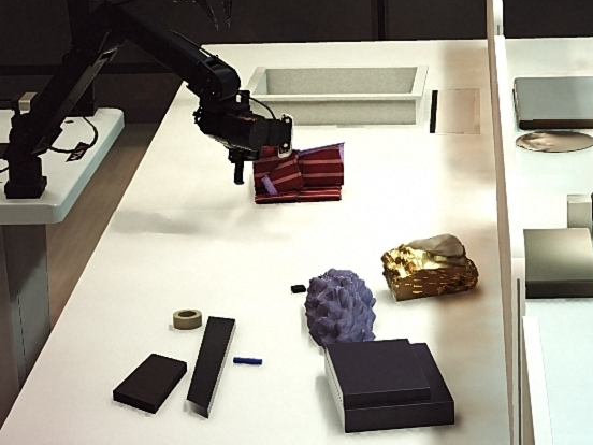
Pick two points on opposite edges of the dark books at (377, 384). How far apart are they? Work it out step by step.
Actual size: about 15.4 cm
Endpoints: (331, 389), (443, 379)
Apparent size = sqrt((443 - 331)^2 + (389 - 379)^2) = 112 px
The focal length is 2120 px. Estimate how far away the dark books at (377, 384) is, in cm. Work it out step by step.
Distance from the camera = focal length * actual size / apparent size = 2120 * 15.4 / 112 = 291.5 cm
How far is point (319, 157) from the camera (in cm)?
386.3
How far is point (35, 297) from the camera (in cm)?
430.2
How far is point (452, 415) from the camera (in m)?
2.807
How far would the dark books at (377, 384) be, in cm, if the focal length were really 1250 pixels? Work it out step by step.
Distance from the camera = focal length * actual size / apparent size = 1250 * 15.4 / 112 = 171.9 cm
